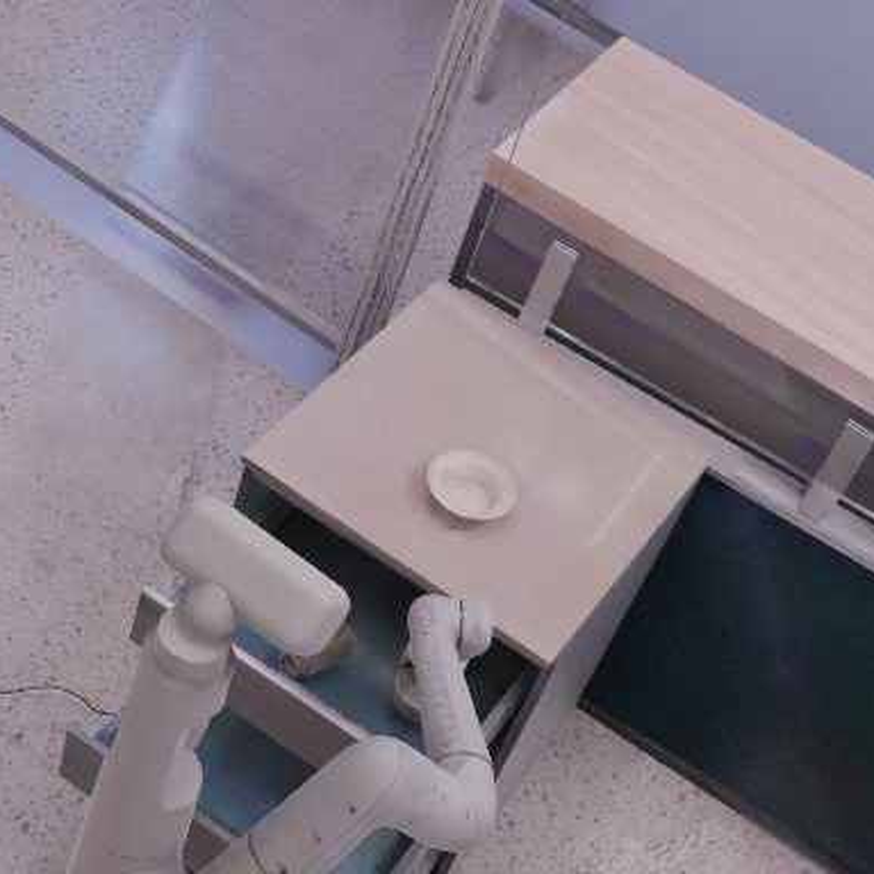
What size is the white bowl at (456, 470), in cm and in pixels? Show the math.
True size ≈ 15.1 cm
Edge pixels: (428, 483), (514, 483)
Size in pixels = 514 - 428 = 86 px
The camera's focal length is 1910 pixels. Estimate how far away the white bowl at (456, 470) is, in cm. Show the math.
Distance = focal length × true size / size in pixels = 1910 × 15.1 / 86 = 335.4 cm
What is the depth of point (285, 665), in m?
3.12
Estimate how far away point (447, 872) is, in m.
3.48
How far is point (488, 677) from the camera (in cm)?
323.8
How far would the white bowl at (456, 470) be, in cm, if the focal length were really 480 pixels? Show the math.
Distance = focal length × true size / size in pixels = 480 × 15.1 / 86 = 84.3 cm
